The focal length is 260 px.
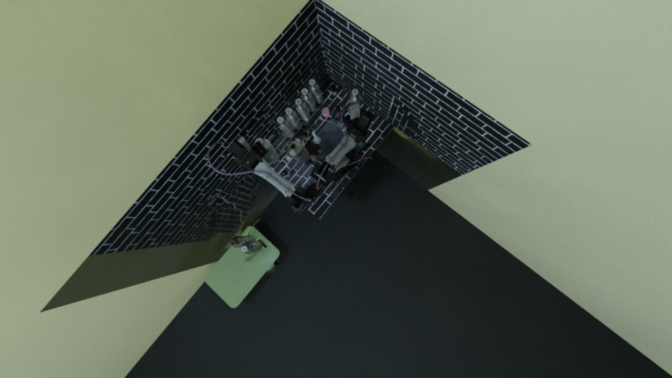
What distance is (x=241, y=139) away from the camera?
3.819 ft

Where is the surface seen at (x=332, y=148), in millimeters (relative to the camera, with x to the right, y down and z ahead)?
(-22, -245, 1561)

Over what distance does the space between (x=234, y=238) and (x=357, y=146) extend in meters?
1.086

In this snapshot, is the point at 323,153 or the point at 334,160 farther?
the point at 323,153

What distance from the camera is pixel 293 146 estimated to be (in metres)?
1.446

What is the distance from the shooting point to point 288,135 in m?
1.550

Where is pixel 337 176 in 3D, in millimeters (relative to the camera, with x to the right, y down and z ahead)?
(10, -74, 1493)

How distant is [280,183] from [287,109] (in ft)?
1.797

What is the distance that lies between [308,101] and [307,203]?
0.579 meters

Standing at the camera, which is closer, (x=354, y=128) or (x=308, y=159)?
(x=354, y=128)

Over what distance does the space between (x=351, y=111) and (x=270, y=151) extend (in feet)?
1.607

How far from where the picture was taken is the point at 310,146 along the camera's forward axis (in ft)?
5.161

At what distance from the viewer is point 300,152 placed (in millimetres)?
1373

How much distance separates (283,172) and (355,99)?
575 mm

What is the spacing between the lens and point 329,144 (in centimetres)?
156.6

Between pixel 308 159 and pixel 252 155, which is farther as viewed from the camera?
pixel 308 159

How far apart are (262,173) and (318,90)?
2.263 ft

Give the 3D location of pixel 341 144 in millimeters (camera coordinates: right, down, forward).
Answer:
(25, -205, 1169)

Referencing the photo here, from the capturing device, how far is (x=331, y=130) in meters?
1.576

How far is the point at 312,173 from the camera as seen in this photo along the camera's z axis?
116.8 centimetres

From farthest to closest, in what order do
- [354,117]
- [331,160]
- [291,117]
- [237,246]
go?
1. [237,246]
2. [291,117]
3. [354,117]
4. [331,160]

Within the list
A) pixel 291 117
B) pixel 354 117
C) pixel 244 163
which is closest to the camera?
pixel 244 163

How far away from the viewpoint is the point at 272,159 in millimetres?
1498
